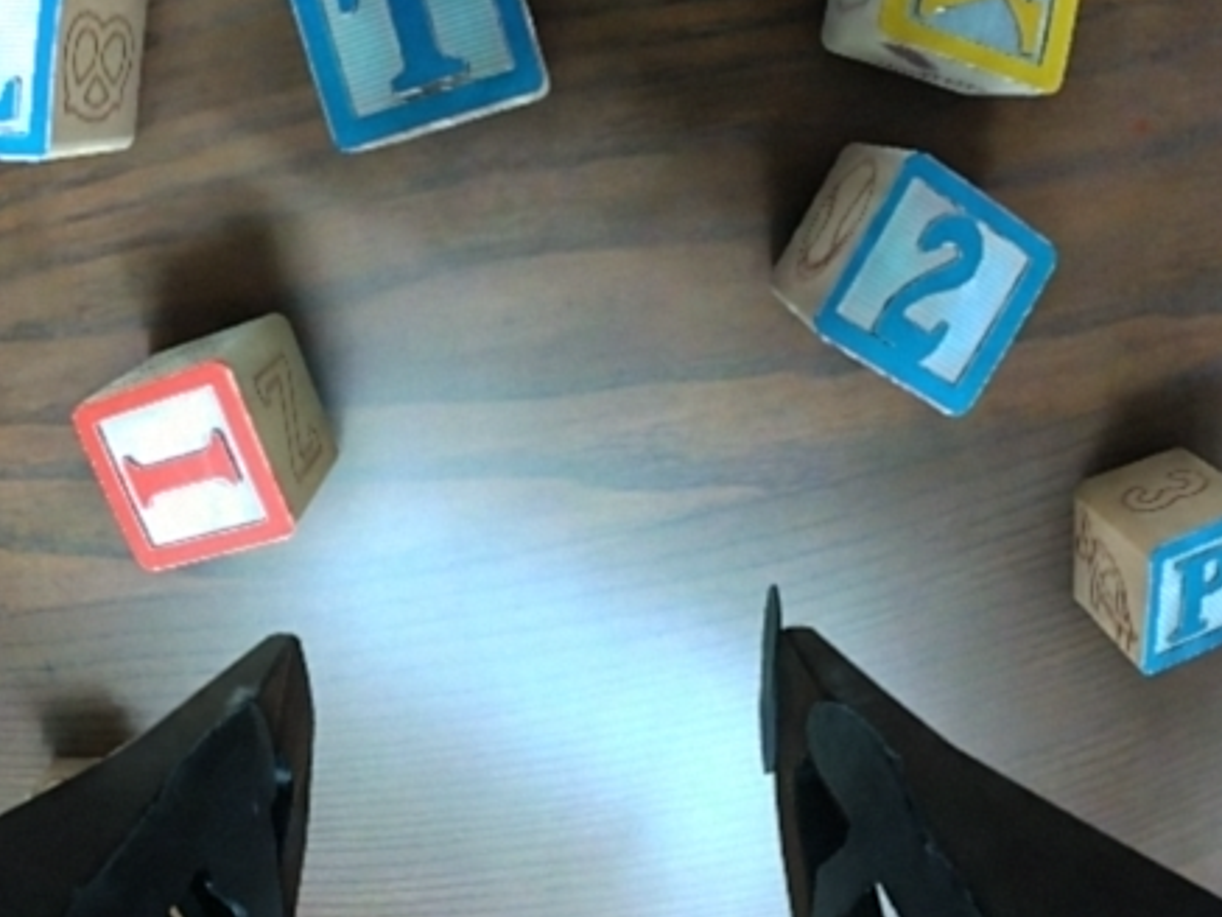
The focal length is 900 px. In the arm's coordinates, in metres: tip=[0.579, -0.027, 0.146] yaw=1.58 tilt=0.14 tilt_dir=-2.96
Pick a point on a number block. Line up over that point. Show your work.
Number block: pixel (899, 272)
Where the gripper would land: (552, 457)
Gap right in the picture ≈ 0.050 m
Gap up in the picture ≈ 0.040 m
Picture right, in the arm's axes = (cos(yaw), sin(yaw)) = (cos(1.58), sin(1.58)) = (-0.009, 1.000)
Picture up, in the arm's axes = (-sin(yaw), cos(yaw)) = (-1.000, -0.009)
Move = gap right × picture right + gap up × picture up = 0.050 × (-0.009, 1.000) + 0.040 × (-1.000, -0.009) = (-0.040, 0.050) m
Target = tip + move = (0.579, -0.027) + (-0.040, 0.050) = (0.539, 0.023) m
Distance to move = √((-0.040)² + 0.050²) = 0.064 m
Lined up before the move (within 0.02 m)? 0.064 ≥ 0.02, so no
